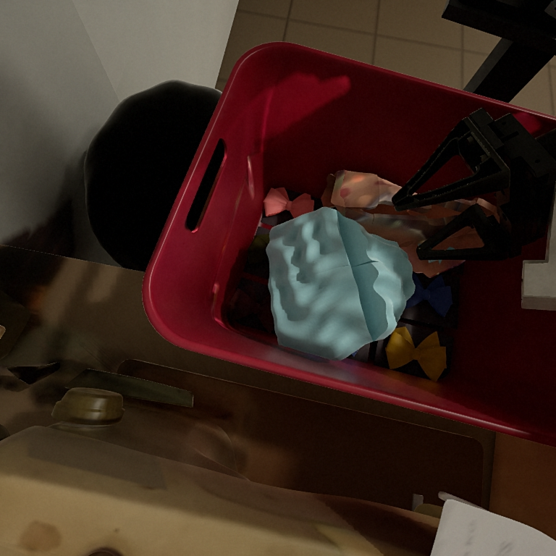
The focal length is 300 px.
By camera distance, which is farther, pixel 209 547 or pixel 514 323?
pixel 514 323

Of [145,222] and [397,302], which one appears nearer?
[397,302]

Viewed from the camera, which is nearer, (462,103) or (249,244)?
(462,103)

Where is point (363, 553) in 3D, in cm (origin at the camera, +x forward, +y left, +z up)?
(16.1, -4.5, -14.6)

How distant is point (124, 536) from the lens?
156mm

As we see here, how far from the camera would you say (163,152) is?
469mm

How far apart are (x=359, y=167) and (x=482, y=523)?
1.141ft

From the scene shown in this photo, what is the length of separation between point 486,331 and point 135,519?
366mm

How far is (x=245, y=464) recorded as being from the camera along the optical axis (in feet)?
1.125

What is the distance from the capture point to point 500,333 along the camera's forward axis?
32.5 centimetres

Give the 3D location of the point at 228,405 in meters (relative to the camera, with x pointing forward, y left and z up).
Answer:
(0.358, 0.058, -0.149)

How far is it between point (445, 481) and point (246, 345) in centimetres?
29.4

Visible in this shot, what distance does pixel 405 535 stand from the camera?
18.3 cm

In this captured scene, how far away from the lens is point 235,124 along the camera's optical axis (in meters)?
0.293

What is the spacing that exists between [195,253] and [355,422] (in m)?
0.267

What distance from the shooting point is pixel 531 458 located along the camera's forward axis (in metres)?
0.324

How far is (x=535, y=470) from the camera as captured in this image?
1.038 ft
